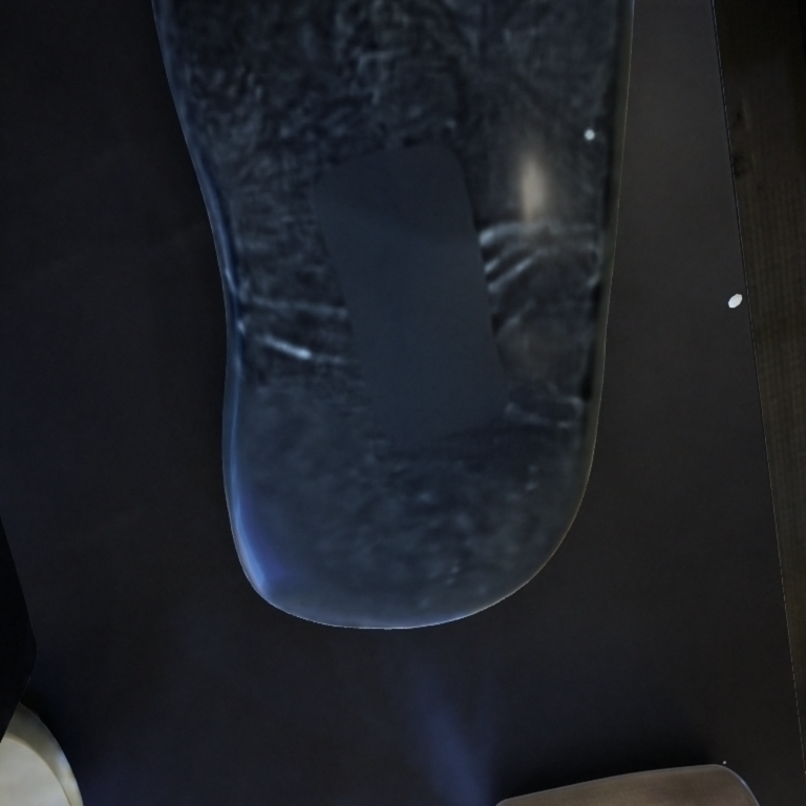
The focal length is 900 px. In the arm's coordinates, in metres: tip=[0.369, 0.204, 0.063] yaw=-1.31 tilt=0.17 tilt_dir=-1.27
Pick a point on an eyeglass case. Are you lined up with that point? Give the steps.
Eyeglass case: pixel (363, 496)
Spot straight below the gripper: (388, 278)
Error right in the image ≈ -0.004 m
Error up in the image ≈ -0.043 m
Image right, in the arm's axes = (cos(yaw), sin(yaw)) = (cos(-1.31), sin(-1.31)) = (0.258, -0.966)
Image up, in the arm's axes = (-sin(yaw), cos(yaw)) = (0.966, 0.258)
Move = error right * image right + error up * image up = -0.004 * (0.258, -0.966) + (-0.043) * (0.966, 0.258) = (-0.043, -0.007) m
New position = tip + move = (0.369, 0.204) + (-0.043, -0.007) = (0.326, 0.197) m
Length of the move = sqrt((-0.043)^2 + (-0.007)^2) = 0.044 m
Lined up (within 0.02 m)? 0.044 >= 0.02, so no
